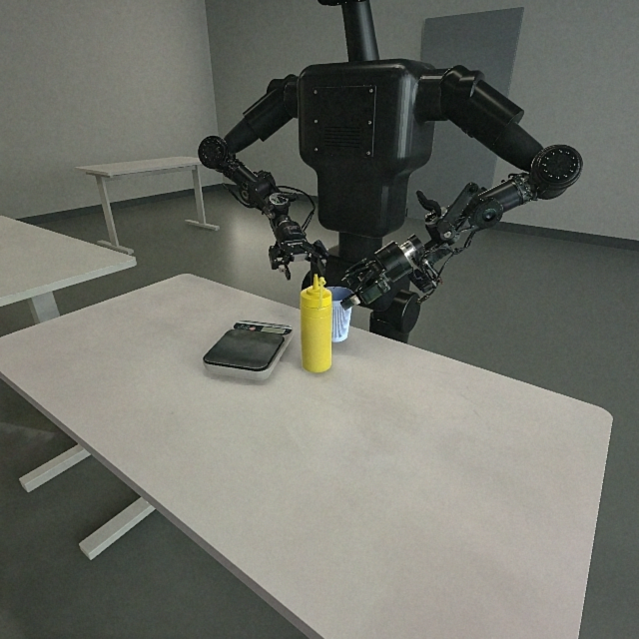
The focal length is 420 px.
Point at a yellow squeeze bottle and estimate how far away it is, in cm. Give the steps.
Location: (319, 324)
Edges: (300, 337), (331, 337)
Size in the image = 331 − 300 = 31 px
Actual size ≈ 6.1 cm
Distance from the camera = focal length × actual size / size in the image = 420 × 6.1 / 31 = 82.6 cm
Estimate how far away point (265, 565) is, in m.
0.498
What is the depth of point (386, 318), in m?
1.149
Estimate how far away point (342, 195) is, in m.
1.065
